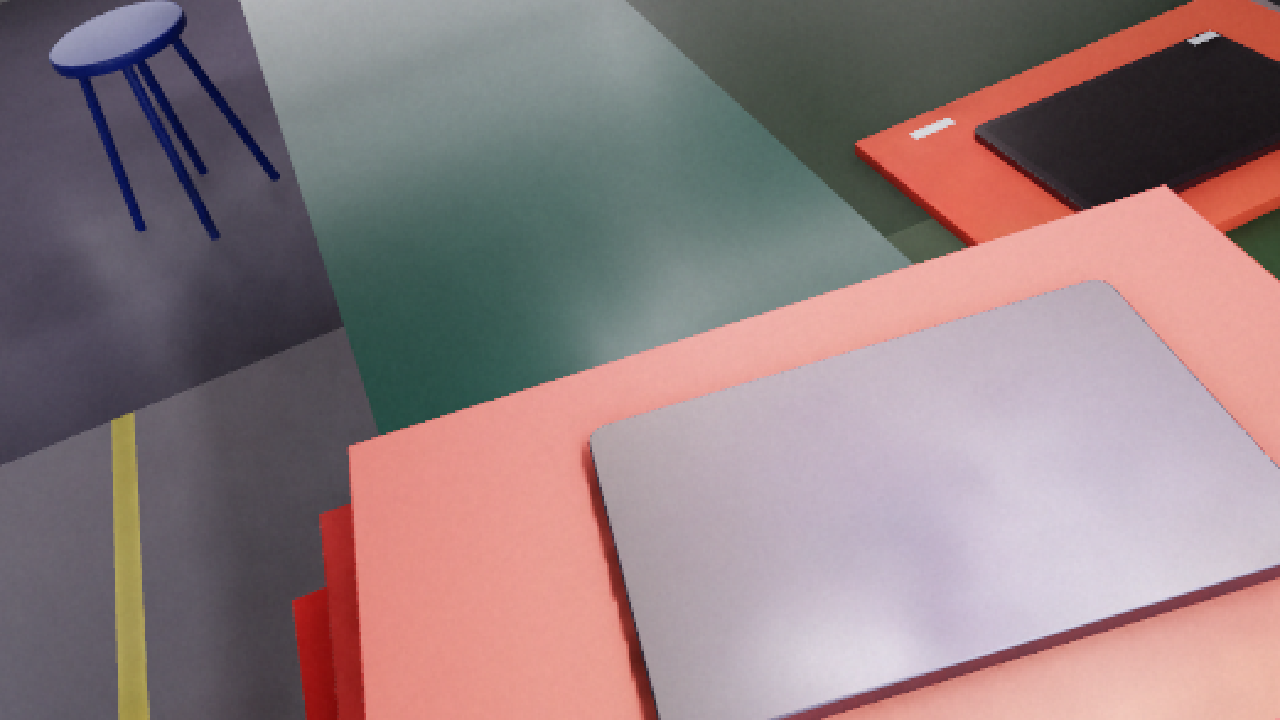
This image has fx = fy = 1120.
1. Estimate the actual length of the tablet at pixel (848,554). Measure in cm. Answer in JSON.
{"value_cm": 25.2}
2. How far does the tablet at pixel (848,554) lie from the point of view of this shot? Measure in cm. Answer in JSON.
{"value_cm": 43.4}
